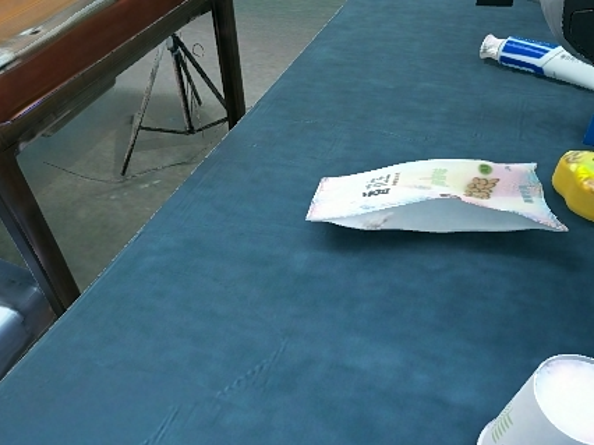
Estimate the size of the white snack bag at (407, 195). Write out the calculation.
True span ≈ 20.6 cm
Endpoints: (314, 195), (543, 195)
Apparent span = 543 − 314 = 229 px
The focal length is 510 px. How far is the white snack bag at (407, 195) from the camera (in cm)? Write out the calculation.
Depth = focal length × true span / apparent span = 510 × 20.6 / 229 = 45.9 cm
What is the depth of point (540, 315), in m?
0.41
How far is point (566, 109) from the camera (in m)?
0.61
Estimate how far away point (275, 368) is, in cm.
39.7
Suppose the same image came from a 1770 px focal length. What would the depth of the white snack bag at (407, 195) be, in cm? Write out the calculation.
Depth = focal length × true span / apparent span = 1770 × 20.6 / 229 = 159.2 cm
